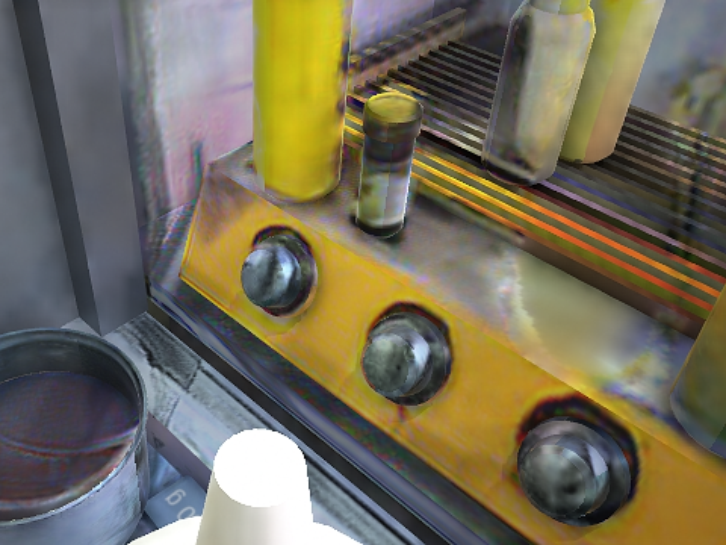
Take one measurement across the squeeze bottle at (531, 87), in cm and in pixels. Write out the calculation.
Actual size ≈ 5.1 cm
Opposite edges: (497, 80), (576, 98)
Size in the image = √((576 - 497)² + (98 - 80)²) = 81 px
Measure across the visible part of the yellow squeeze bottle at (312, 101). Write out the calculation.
Actual size ≈ 6.2 cm
Opposite edges: (252, 101), (346, 101)
Size in the image = 346 - 252 = 94 px
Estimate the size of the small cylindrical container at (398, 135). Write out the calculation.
Actual size ≈ 9.6 cm
Opposite edges: (375, 237), (396, 92)
Size in the image = √((396 - 375)² + (237 - 92)²) = 147 px
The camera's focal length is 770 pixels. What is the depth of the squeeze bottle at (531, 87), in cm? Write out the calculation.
Depth = focal length × actual size / size in the image = 770 × 5.1 / 81 = 48.5 cm
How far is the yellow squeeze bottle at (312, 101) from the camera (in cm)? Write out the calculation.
Depth = focal length × actual size / size in the image = 770 × 6.2 / 94 = 50.8 cm
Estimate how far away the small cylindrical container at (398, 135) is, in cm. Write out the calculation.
Depth = focal length × actual size / size in the image = 770 × 9.6 / 147 = 50.3 cm
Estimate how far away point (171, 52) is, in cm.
66.9
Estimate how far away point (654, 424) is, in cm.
40.3
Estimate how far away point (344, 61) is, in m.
0.493
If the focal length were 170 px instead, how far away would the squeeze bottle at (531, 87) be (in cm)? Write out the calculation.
Depth = focal length × actual size / size in the image = 170 × 5.1 / 81 = 10.7 cm
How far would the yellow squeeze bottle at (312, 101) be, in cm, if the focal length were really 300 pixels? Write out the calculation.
Depth = focal length × actual size / size in the image = 300 × 6.2 / 94 = 19.8 cm
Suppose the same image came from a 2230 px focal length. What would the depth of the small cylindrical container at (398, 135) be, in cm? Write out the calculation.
Depth = focal length × actual size / size in the image = 2230 × 9.6 / 147 = 145.6 cm
